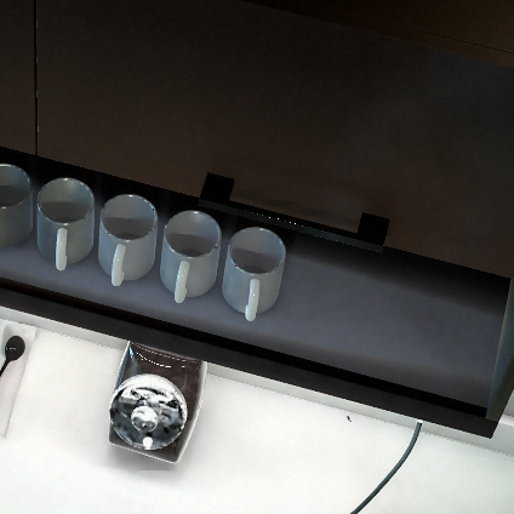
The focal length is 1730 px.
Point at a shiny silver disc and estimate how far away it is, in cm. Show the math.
Pixel: (136, 405)
Endpoints: (109, 412), (186, 412)
Size in the image = 186 - 109 = 77 px
True size: about 13.0 cm
Distance = focal length * true size / size in the image = 1730 * 13.0 / 77 = 292.1 cm
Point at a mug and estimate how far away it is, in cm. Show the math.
Pixel: (251, 278)
Endpoints: (244, 312), (261, 227)
Size in the image = sqrt((261 - 244)^2 + (312 - 227)^2) = 87 px
True size: about 12.4 cm
Distance = focal length * true size / size in the image = 1730 * 12.4 / 87 = 246.6 cm
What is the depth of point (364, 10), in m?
1.824
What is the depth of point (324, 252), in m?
2.498
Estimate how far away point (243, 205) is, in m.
2.049
